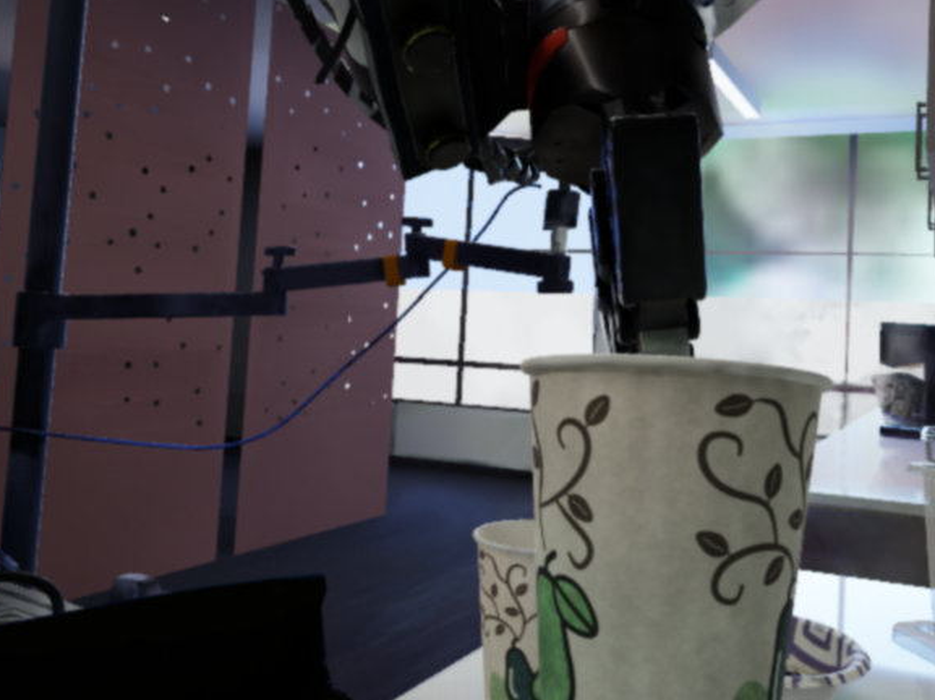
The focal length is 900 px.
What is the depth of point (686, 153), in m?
0.274
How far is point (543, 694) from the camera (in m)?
0.235
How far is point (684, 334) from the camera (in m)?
0.285
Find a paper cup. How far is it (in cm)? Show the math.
Pixel: (702, 623)
Opposite edges: (534, 552), (800, 552)
Span in pixels = 800 - 534 = 266 px
True span ≈ 6.9 cm
Distance from the camera = focal length · true span / span in pixels = 900 · 6.9 / 266 = 23.3 cm
